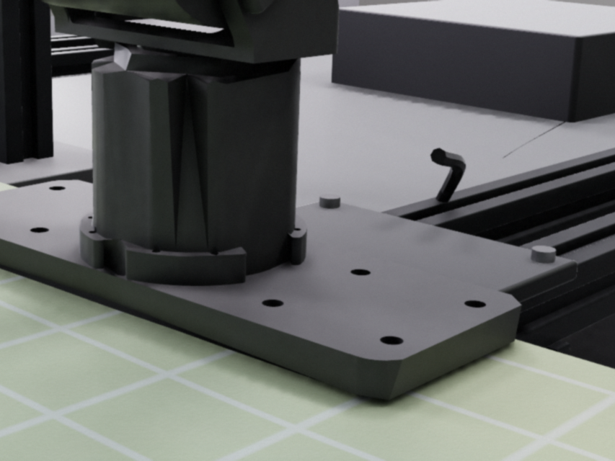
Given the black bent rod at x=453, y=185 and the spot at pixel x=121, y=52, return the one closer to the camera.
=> The spot at pixel x=121, y=52, by the look of it.
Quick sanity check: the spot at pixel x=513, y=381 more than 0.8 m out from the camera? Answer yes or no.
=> No.
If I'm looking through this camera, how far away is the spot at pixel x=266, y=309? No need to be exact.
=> I'd say 0.32 m.
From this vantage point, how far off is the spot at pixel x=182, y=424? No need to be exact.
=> The camera is 0.28 m from the spot at pixel x=182, y=424.
